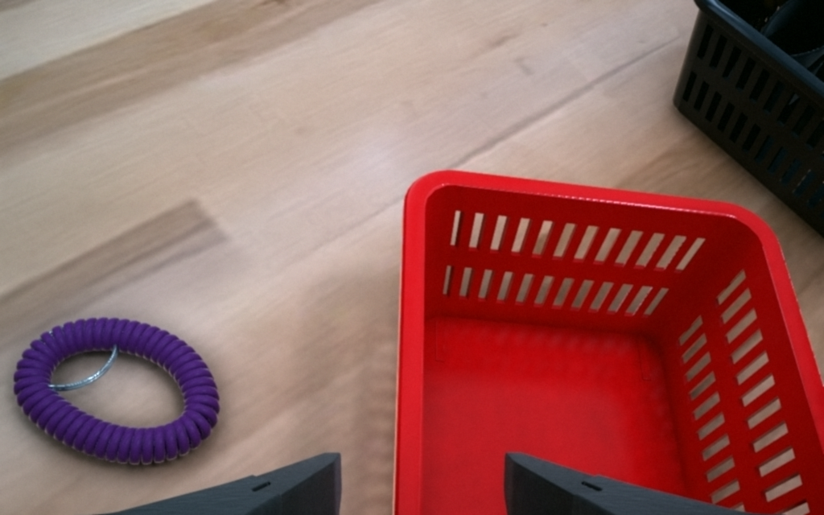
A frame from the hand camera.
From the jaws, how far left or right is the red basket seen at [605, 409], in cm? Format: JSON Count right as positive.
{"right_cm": 6.1}
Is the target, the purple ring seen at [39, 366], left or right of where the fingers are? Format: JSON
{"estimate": "left"}
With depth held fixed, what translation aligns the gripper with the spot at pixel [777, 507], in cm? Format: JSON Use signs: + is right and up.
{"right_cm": 9.5, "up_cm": -2.9}
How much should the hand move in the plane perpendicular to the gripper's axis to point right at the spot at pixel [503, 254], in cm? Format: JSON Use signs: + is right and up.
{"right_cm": 2.7, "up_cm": 2.6}
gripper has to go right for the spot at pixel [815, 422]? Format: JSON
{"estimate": true}
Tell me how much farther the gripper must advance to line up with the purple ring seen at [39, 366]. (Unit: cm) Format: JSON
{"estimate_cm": 6.0}
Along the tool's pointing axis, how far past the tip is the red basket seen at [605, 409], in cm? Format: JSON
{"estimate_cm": 8.5}
